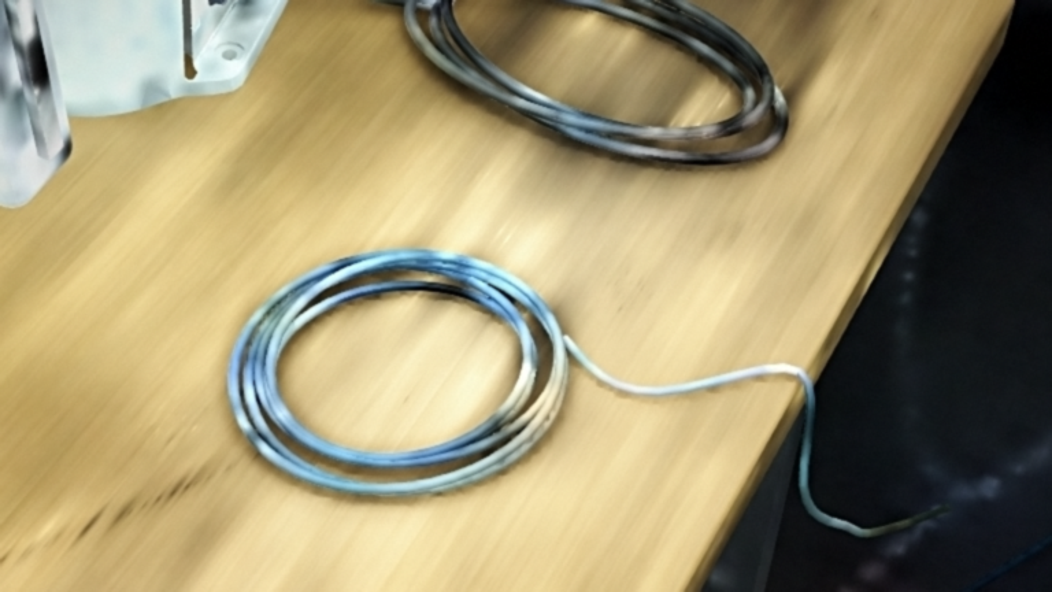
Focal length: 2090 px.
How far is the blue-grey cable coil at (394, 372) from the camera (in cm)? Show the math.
Actual size ≈ 16.1 cm
Opposite edges: (227, 372), (568, 372)
Apparent size = 568 - 227 = 341 px
Distance from the camera = focal length · actual size / apparent size = 2090 · 16.1 / 341 = 98.7 cm
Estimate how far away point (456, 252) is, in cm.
105.9
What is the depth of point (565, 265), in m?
1.06
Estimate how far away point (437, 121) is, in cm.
112.4
